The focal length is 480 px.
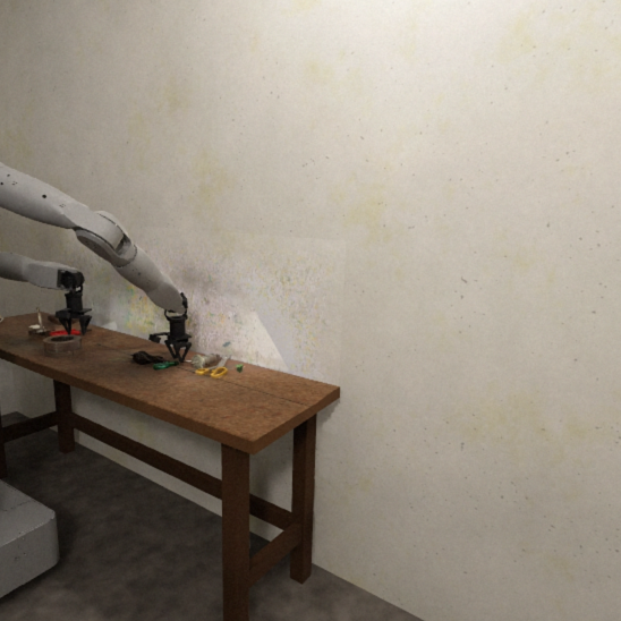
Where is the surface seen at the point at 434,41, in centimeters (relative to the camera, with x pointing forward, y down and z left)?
(134.6, -75.7, -35.0)

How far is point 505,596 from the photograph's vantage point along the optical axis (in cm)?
144.9

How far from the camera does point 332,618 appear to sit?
1641mm

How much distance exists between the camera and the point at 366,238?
1.560m

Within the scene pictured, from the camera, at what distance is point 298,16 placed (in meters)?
1.589

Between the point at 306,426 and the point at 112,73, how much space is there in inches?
69.76

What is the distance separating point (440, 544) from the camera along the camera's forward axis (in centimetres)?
155.6

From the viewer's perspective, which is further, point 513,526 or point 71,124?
point 71,124

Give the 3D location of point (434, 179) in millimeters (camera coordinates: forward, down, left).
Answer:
(1402, -385, -366)

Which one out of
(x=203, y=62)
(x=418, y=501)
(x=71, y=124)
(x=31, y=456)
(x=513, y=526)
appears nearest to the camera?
(x=513, y=526)

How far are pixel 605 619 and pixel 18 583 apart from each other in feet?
6.131

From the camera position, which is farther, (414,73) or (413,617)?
(413,617)

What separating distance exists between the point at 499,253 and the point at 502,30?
1.894 ft

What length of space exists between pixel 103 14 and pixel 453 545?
2554 mm

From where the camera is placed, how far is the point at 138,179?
2183mm

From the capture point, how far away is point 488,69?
127.4cm

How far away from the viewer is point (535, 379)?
1.312m
